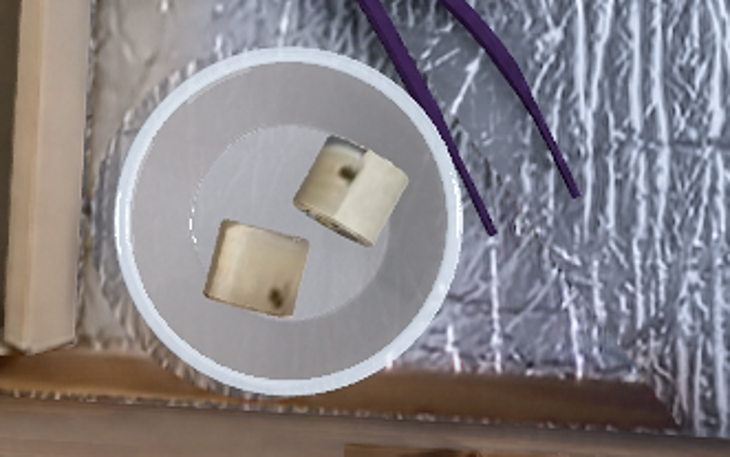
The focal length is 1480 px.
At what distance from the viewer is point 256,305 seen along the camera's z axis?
295 mm

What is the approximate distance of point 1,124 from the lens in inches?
12.36

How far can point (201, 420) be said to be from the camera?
287 mm

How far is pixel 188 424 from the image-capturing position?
27.7 centimetres

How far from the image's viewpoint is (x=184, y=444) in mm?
245

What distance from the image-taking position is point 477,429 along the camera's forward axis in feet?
0.992

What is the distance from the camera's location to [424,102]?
313 millimetres

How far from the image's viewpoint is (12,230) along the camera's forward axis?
0.266 m

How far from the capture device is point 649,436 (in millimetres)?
310
